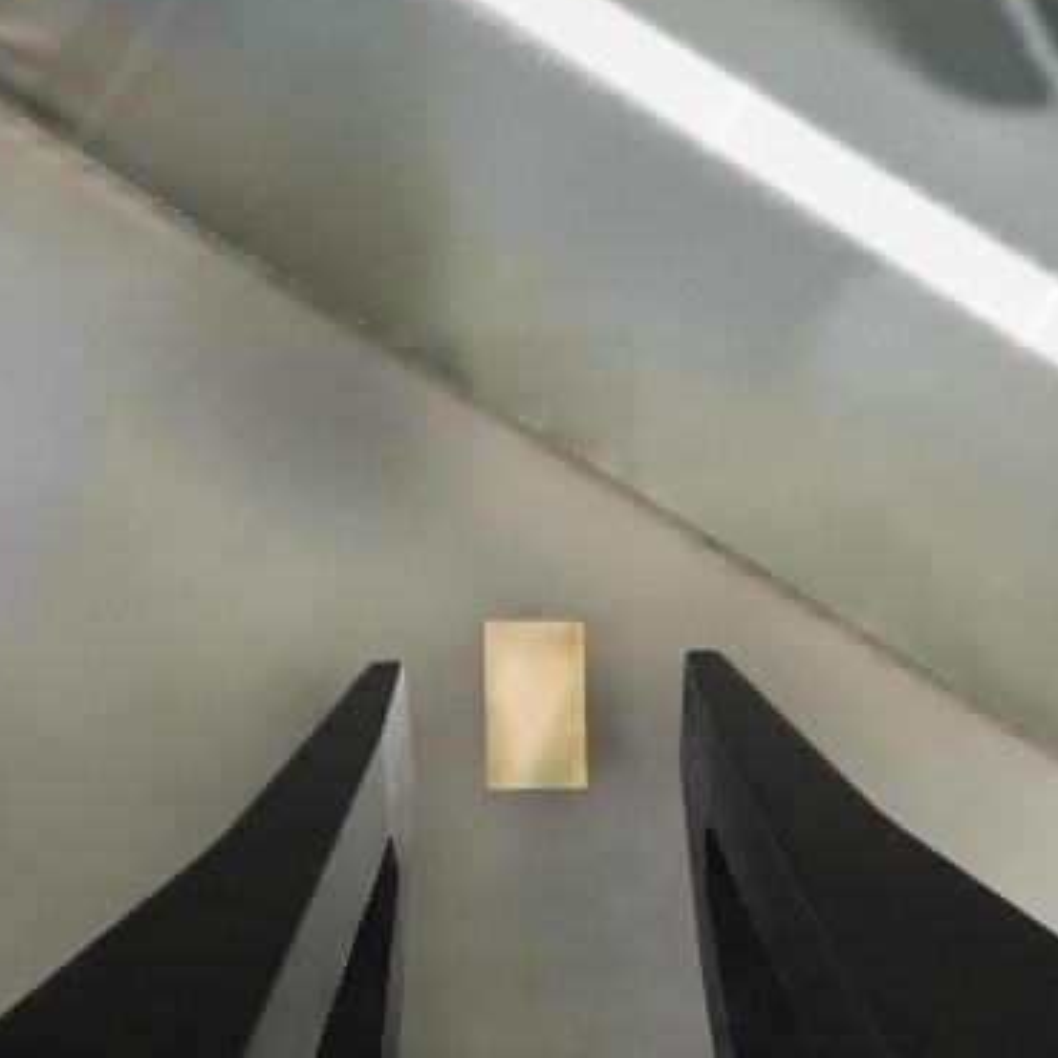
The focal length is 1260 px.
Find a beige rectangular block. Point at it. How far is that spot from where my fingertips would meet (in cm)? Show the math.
Where the fingertips would meet: pixel (545, 710), depth ≈ 11.3 cm
Beige rectangular block: pixel (537, 686), depth ≈ 12.7 cm
Ahead = object depth - fingertip depth = 12.7 - 11.3 = 1.4 cm
Right of the fingertips ≈ -0.1 cm
Down from the fingertips ≈ 0.1 cm
Total distance = sqrt(ahead^2 + right^2 + down^2) = sqrt(1.4^2 + (-0.1)^2 + 0.1^2) = 1.4 cm
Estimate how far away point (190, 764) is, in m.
0.129
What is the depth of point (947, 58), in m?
0.130
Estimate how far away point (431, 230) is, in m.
0.128
